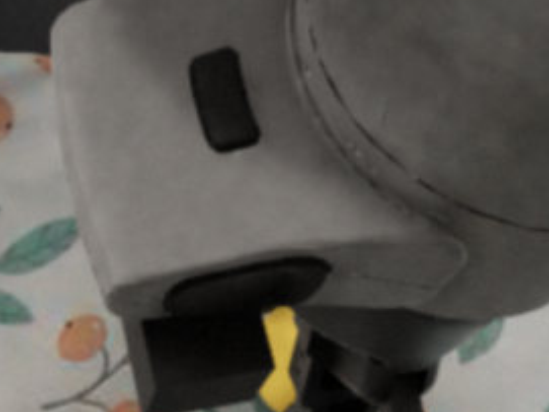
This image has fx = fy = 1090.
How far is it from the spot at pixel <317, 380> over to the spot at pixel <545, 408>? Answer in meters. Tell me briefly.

Close to 0.139 m.

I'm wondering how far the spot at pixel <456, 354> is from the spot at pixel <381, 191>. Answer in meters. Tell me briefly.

It's about 0.248 m.

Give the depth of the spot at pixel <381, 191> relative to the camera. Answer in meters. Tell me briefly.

Approximately 0.198 m.

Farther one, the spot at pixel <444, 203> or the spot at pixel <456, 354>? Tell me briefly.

The spot at pixel <456, 354>, I'd say.

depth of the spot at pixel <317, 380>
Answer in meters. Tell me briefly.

0.321 m, roughly.

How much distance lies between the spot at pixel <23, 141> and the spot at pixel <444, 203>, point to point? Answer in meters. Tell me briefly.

About 0.330 m, straight-line.

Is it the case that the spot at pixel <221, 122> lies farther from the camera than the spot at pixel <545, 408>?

No.

